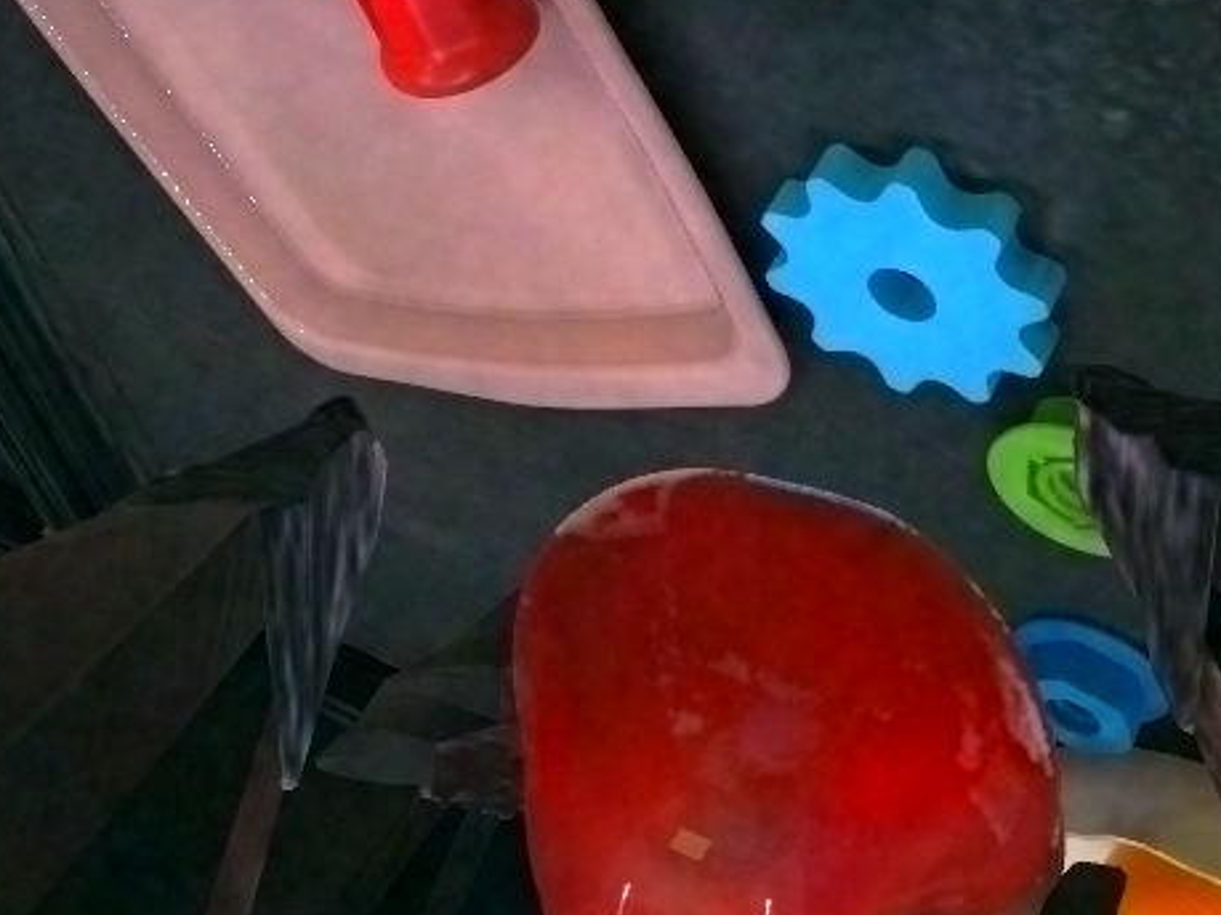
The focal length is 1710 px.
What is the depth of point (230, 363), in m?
0.471
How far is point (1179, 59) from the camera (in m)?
0.241
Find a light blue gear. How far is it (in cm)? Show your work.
Pixel: (860, 267)
Edge pixels: (774, 197), (1053, 345)
Span in the image = √((1053 − 774)² + (345 − 197)²) = 316 px
Physical span ≈ 5.3 cm
Depth = focal length × physical span ÷ span in the image = 1710 × 5.3 ÷ 316 = 28.7 cm
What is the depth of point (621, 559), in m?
0.161
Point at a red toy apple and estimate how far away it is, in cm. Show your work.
Pixel: (724, 679)
Edge pixels: (526, 831), (995, 611)
Span in the image = √((995 − 526)² + (831 − 611)²) = 518 px
Physical span ≈ 4.7 cm
Depth = focal length × physical span ÷ span in the image = 1710 × 4.7 ÷ 518 = 15.5 cm
